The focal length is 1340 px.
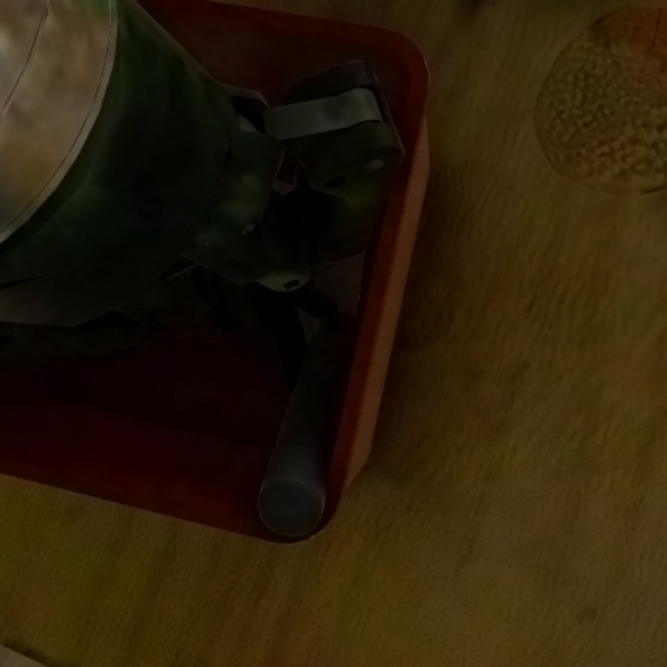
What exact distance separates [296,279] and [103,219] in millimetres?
115

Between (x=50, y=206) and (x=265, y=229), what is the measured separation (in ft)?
0.355

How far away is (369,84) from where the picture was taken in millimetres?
321

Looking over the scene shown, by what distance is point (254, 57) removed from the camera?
369 mm

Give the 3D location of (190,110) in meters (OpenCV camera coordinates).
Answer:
(-0.030, -0.047, 0.279)

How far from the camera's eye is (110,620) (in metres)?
0.439

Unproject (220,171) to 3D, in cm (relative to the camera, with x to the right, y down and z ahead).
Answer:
(-2.6, -3.7, 30.3)

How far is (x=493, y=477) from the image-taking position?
1.362 feet

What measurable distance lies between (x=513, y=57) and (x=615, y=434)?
0.122m

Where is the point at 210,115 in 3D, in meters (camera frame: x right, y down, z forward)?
(-0.027, -0.047, 0.288)

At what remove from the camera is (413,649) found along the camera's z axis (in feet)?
1.369

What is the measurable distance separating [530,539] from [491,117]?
13.1 centimetres

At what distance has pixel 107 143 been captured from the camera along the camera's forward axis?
250 mm

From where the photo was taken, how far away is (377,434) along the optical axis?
424 millimetres

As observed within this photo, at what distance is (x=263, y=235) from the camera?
349 millimetres

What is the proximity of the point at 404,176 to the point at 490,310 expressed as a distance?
0.099m

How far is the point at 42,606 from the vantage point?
1.456ft

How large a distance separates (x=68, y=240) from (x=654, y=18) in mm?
231
